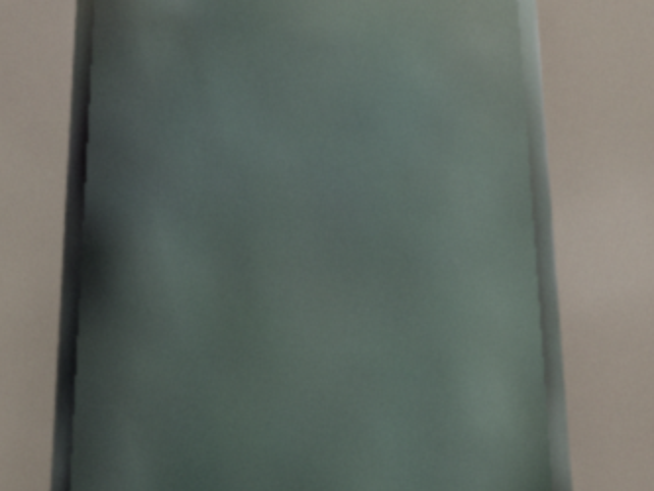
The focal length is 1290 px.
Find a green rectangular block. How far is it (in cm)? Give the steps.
Position in the image: (222, 238)
Endpoints: (59, 337), (563, 364)
Size in pixels = √((563 − 59)² + (364 − 337)²) = 505 px
Actual size ≈ 4.1 cm
Distance = focal length × actual size / size in pixels = 1290 × 4.1 / 505 = 10.5 cm
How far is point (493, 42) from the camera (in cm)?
11.0
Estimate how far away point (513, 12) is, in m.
0.111
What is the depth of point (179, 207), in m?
0.108
